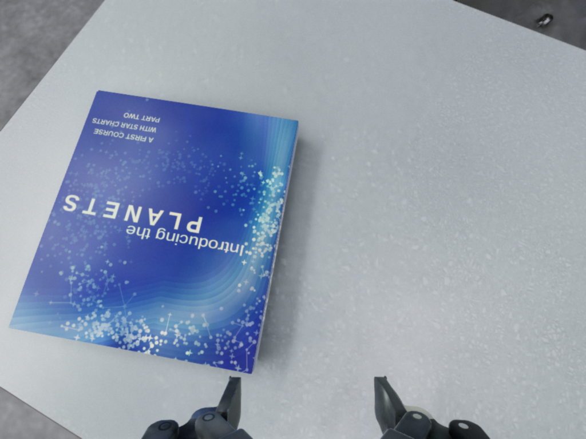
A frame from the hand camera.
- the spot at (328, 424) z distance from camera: 250 millimetres
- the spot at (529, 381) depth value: 257 millimetres
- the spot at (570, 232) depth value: 286 millimetres
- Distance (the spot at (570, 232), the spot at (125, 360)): 461 millimetres
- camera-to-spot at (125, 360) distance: 263 millimetres
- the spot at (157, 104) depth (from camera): 281 millimetres
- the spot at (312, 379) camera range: 258 millimetres
